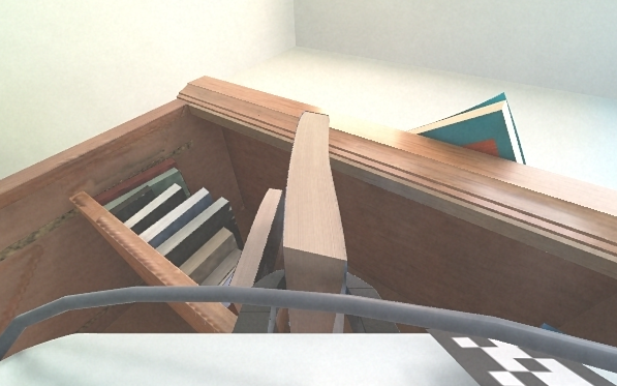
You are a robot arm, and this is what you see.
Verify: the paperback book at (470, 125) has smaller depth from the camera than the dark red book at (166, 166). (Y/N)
Y

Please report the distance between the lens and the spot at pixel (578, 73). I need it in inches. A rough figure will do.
55 in

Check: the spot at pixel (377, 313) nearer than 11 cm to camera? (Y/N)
Y

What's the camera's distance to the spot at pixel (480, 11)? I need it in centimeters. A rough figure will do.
146 cm

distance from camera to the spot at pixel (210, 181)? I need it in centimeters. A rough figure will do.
66 cm

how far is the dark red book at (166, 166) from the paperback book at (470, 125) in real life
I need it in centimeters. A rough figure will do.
50 cm

